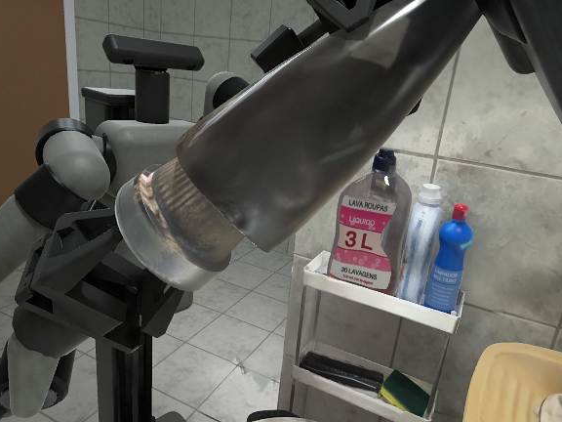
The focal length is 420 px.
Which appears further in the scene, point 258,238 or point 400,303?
point 400,303

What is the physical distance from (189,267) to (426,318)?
0.69 metres

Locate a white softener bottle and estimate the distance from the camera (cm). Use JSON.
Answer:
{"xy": [410, 268], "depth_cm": 85.1}

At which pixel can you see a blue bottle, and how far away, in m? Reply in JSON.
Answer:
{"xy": [444, 276], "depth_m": 0.823}

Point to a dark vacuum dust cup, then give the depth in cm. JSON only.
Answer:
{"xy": [278, 164], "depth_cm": 24.5}

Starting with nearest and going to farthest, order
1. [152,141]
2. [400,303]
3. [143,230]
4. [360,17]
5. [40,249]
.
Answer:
[360,17] < [143,230] < [40,249] < [152,141] < [400,303]

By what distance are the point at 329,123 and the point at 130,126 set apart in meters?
0.56

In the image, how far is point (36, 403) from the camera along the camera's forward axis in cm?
35.3

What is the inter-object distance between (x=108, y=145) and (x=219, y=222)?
50.5 centimetres

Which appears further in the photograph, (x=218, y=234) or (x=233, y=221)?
(x=218, y=234)

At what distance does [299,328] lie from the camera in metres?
1.01

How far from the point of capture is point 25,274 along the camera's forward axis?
308mm

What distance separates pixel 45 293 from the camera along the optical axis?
29.4 centimetres

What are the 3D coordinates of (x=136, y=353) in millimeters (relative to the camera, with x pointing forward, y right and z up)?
(1023, -346, -340)

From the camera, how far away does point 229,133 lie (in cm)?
25.3

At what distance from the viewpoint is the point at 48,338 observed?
327 millimetres

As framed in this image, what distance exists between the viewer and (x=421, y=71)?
258 mm

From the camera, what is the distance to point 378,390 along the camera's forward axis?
3.275 ft

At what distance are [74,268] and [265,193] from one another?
0.14 metres

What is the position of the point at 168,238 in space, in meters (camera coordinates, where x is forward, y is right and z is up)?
(0.276, -0.073, -0.018)
